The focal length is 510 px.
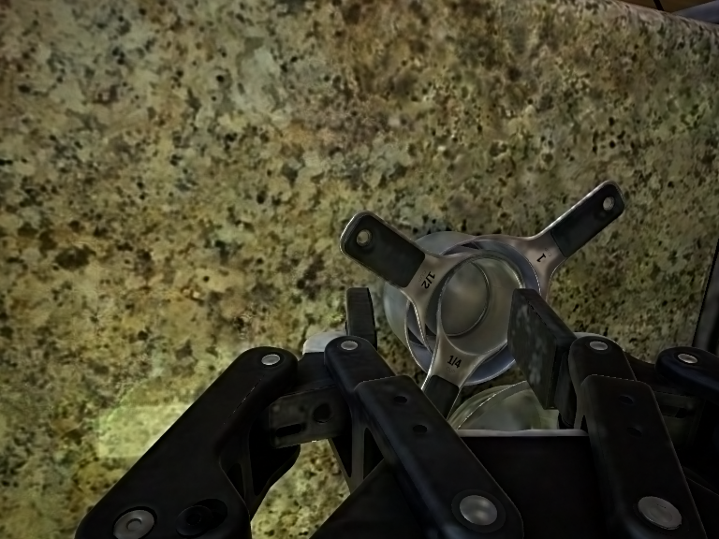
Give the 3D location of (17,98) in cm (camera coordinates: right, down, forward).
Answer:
(-16.1, -8.0, 23.9)

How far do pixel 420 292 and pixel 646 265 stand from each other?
0.21 metres

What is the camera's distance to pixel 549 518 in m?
0.08

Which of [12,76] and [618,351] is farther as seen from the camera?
[12,76]

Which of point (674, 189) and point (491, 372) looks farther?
point (674, 189)

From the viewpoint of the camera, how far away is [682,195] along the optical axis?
370 mm

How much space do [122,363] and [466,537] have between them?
0.855 feet

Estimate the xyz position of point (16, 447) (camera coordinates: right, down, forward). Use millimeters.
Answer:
(-185, 96, 275)

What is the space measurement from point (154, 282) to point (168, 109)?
0.09 meters

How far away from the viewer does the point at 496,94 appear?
31.0cm

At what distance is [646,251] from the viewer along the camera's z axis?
1.222ft

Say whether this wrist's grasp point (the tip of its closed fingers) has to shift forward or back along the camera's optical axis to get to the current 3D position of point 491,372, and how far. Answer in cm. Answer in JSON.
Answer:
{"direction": "forward", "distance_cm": 13.1}

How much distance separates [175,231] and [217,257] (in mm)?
26

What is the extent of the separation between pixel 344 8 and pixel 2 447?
0.978ft

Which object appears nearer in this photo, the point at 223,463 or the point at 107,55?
the point at 223,463

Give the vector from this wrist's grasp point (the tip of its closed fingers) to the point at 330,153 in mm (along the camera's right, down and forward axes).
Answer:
(-42, -79, 118)

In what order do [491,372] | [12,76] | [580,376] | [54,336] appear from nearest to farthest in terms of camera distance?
[580,376]
[12,76]
[54,336]
[491,372]

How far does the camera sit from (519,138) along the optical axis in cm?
32.1

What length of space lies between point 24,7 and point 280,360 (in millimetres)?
227

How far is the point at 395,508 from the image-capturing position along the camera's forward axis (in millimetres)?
78

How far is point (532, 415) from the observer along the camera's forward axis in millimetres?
371

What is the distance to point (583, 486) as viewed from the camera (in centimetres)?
8.3

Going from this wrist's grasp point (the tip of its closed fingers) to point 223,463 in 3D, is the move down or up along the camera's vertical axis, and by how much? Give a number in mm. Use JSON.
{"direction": "down", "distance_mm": 20}

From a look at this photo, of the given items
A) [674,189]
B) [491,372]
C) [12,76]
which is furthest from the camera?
[674,189]

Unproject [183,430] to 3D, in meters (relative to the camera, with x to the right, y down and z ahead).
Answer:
(-0.031, 0.029, 0.091)

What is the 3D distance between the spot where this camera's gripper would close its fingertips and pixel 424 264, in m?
0.10

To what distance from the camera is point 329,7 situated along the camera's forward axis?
270 mm
